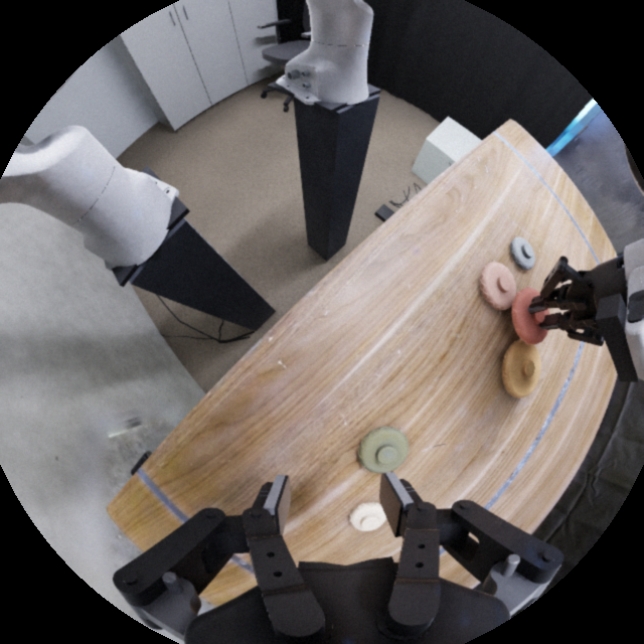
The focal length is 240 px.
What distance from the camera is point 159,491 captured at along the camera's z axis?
0.868 ft

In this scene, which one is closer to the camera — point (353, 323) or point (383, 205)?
point (353, 323)

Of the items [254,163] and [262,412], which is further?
[254,163]

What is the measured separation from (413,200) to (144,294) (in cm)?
148.8

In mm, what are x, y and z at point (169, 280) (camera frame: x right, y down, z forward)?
(-289, -79, 393)

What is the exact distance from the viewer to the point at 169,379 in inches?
36.52

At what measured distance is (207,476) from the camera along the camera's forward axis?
10.73 inches

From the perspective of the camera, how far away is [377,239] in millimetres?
318

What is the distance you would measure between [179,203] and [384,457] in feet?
1.561

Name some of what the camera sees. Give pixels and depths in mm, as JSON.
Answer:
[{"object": "green ring", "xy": [381, 454], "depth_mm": 256}, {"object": "small cream ring", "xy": [374, 518], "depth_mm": 243}, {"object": "yellow orange ring", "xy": [520, 378], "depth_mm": 277}, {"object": "pink ring", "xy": [492, 281], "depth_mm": 295}, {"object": "red ring", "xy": [523, 329], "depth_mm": 256}, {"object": "blue grey ring", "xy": [526, 261], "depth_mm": 302}]

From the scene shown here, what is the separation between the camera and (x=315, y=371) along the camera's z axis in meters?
0.295

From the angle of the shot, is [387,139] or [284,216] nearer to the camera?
[284,216]

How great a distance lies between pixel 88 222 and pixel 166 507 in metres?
0.443

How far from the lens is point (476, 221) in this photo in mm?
327

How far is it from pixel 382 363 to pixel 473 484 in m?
0.266

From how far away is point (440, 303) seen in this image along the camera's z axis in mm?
308

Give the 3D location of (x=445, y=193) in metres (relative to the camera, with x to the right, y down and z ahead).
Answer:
(0.207, -0.216, 0.332)

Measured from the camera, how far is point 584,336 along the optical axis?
0.585 ft
